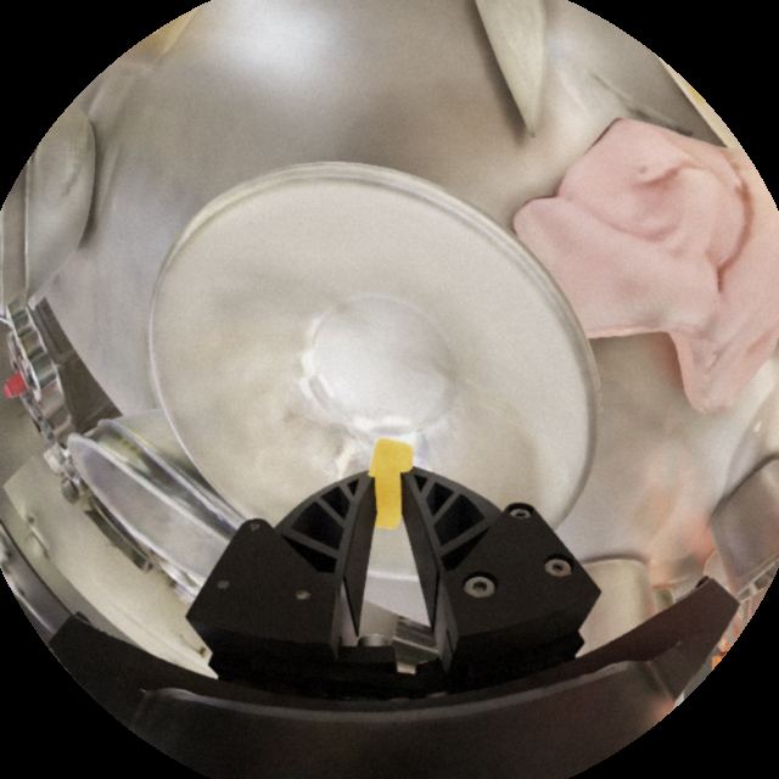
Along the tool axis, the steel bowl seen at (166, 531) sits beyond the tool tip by 10 cm.
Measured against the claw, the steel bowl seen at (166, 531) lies left.
